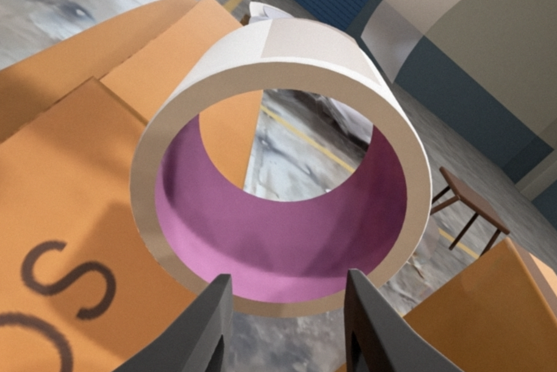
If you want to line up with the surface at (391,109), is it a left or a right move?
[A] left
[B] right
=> B
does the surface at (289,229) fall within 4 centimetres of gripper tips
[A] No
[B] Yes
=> A
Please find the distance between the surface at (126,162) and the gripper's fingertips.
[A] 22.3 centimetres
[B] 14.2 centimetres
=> A
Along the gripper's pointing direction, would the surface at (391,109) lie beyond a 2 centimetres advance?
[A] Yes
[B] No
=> A
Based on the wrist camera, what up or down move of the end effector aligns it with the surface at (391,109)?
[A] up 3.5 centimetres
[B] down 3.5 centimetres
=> A
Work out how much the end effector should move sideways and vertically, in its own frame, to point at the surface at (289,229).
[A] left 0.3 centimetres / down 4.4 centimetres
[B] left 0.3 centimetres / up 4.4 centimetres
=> A
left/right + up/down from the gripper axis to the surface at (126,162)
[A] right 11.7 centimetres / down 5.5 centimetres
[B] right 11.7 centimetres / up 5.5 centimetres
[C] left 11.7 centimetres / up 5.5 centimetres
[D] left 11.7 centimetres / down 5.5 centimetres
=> D
